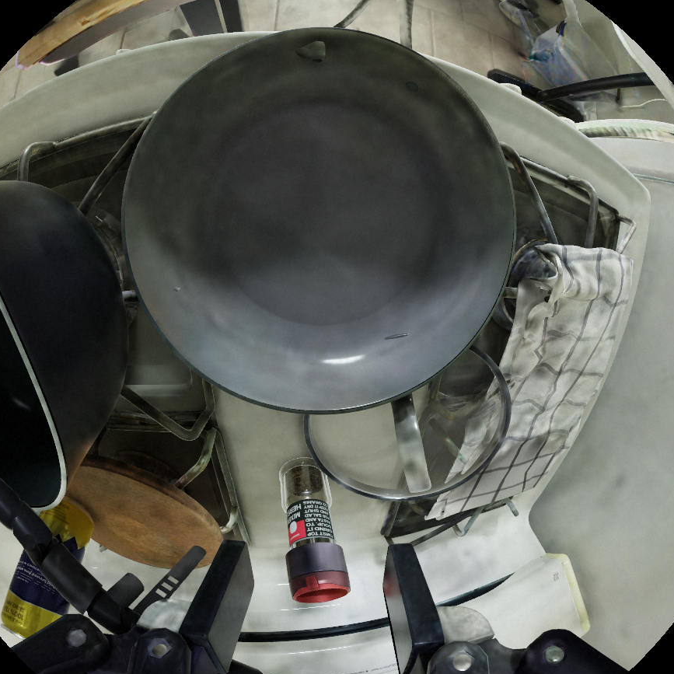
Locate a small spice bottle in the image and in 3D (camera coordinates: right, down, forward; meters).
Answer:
(312, 567), at (-0.015, 0.144, 0.149)

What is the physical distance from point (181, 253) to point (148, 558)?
0.319 metres

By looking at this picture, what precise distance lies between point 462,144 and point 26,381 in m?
0.327

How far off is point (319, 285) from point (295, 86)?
0.400 feet

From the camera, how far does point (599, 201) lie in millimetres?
191

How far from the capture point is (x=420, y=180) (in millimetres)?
166

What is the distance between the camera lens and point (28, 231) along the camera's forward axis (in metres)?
0.060

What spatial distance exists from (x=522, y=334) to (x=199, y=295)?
0.213 meters

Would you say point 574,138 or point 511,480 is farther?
point 511,480

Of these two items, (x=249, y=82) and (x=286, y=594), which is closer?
(x=249, y=82)

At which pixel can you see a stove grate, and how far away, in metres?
[533, 193], 0.149 metres

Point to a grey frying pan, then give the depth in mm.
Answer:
(281,245), 165 mm

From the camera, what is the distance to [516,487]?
10.88 inches

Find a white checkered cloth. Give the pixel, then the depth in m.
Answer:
(543, 350), 0.196 m

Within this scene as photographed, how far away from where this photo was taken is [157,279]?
13.2cm

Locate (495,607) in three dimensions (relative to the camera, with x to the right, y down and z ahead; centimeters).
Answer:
(21.3, 34.9, 23.8)

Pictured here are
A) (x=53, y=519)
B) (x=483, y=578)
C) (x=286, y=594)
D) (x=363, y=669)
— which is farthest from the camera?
(x=483, y=578)

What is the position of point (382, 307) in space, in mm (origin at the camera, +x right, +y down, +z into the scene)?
(29, -19, 188)

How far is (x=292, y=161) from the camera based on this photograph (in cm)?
15.0

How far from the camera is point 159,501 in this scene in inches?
7.08

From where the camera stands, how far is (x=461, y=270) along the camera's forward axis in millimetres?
176
